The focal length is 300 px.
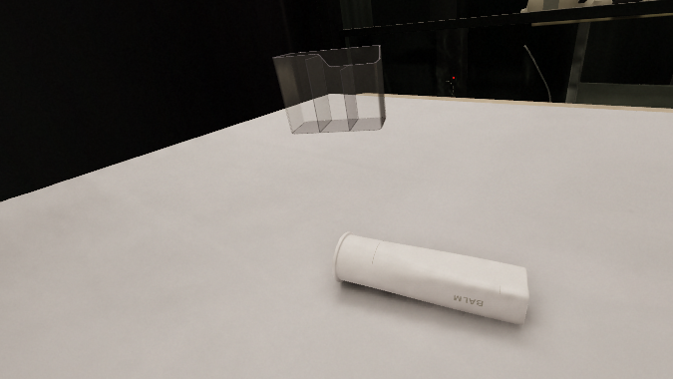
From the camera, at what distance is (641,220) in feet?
0.505

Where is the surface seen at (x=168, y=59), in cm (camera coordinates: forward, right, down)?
(112.9, -57.0, -47.7)

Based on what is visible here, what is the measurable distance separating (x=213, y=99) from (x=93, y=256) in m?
1.165

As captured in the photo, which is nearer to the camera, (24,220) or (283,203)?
(283,203)

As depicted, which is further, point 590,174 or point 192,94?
point 192,94

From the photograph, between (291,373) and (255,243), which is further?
(255,243)

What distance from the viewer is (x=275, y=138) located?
0.409 m

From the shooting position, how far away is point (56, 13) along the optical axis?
0.919 m

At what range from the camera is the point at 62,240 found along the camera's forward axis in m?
0.262

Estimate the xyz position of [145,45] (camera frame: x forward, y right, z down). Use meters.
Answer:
(1.065, -0.612, -0.493)

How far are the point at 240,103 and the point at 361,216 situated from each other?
1.292m

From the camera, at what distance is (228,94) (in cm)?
132.8

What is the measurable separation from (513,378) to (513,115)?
1.097 feet

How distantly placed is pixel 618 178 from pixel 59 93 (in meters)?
1.281

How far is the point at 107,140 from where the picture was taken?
1.090 meters

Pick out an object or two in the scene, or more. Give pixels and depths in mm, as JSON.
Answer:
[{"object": "white tapered container", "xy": [394, 275], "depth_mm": 139}]

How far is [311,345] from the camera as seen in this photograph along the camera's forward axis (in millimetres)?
139

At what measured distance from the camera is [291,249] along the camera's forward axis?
198 millimetres
